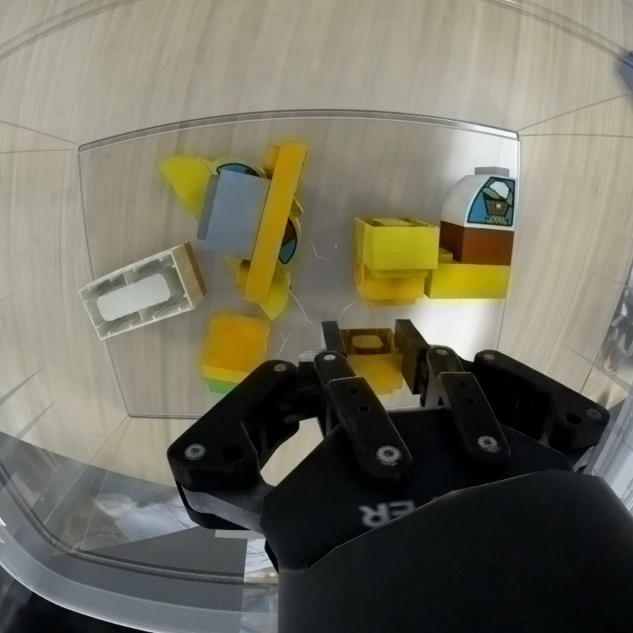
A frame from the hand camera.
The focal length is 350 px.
distance from camera to the yellow toy block @ (x=410, y=246), in m? Return JSON.
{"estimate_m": 0.146}
Give me the direct distance from the point at (x=465, y=521) to the yellow toy block @ (x=410, y=246). [m] Return JSON.
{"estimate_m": 0.127}
What's the range from the camera to the point at (x=400, y=475), in m? Return JSON.
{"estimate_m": 0.067}
Guess how far the point at (x=329, y=446) is from the lens. [m] Return JSON.
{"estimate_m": 0.084}
the camera and the point at (x=403, y=255) more than 0.26m apart? Return JSON.
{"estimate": false}
